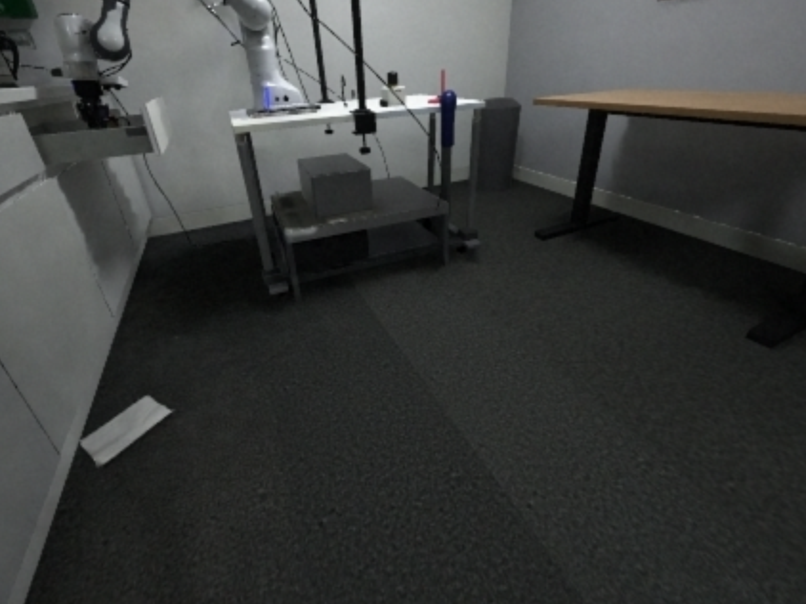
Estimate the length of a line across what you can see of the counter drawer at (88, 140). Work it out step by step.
Actual size ~ 46.8 cm
Edges: (38, 152), (169, 123)
Size in pixels = sqrt((169 - 38)**2 + (152 - 123)**2) = 134 px
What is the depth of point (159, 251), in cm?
218.9
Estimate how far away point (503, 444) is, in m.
0.980
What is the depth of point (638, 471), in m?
0.901
